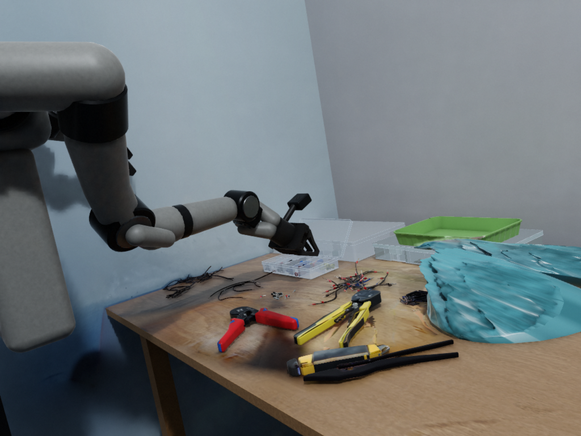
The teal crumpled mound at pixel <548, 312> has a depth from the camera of 71.3 cm.
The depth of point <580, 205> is 107.2 cm.
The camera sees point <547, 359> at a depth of 63.2 cm.
